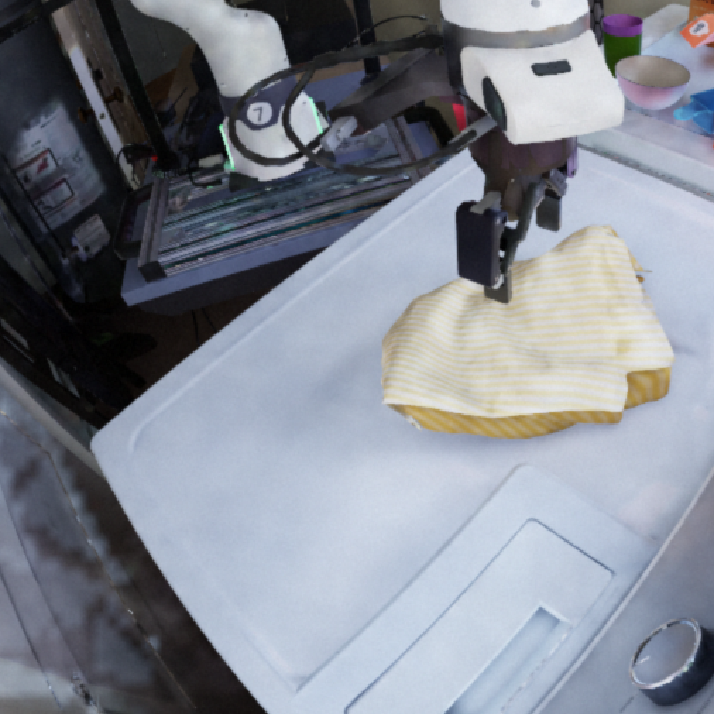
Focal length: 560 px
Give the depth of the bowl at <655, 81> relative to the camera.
0.738 meters

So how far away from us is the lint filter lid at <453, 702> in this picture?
0.373 meters

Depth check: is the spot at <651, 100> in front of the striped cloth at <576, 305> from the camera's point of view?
No

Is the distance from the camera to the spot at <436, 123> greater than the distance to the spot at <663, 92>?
Yes

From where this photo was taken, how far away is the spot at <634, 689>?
0.266 meters

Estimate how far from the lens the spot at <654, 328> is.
0.432 meters

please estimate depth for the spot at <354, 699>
0.379 meters

